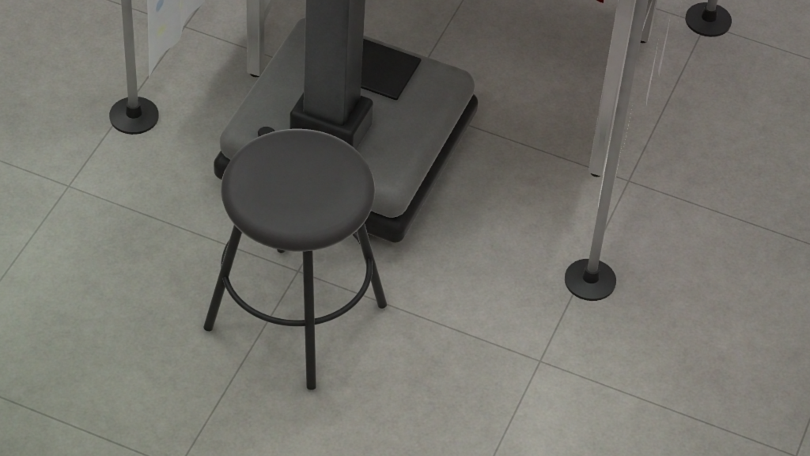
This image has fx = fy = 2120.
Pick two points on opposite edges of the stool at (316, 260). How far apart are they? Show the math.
Physical span ≈ 36.0 cm
Edge pixels: (223, 249), (377, 268)
Apparent span = √((377 - 223)² + (268 - 249)²) = 155 px
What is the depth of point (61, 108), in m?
5.196
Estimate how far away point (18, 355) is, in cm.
470.9
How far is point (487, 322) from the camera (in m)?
4.834
